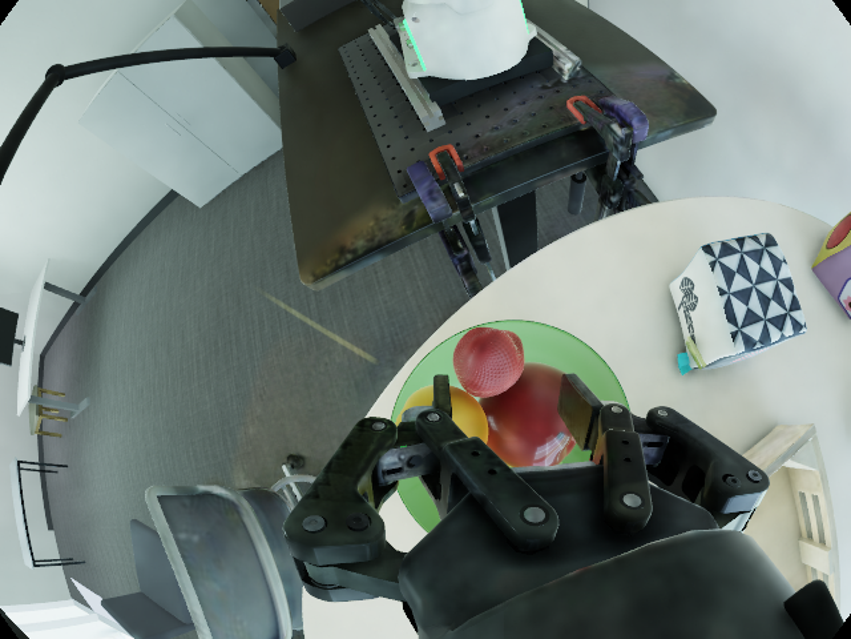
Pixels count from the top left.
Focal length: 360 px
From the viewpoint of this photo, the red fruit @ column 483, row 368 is 0.195 meters away.
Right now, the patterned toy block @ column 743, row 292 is 0.184 meters from the gripper tips.
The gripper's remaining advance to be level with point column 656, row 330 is 0.098 meters.
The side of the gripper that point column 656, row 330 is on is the right.
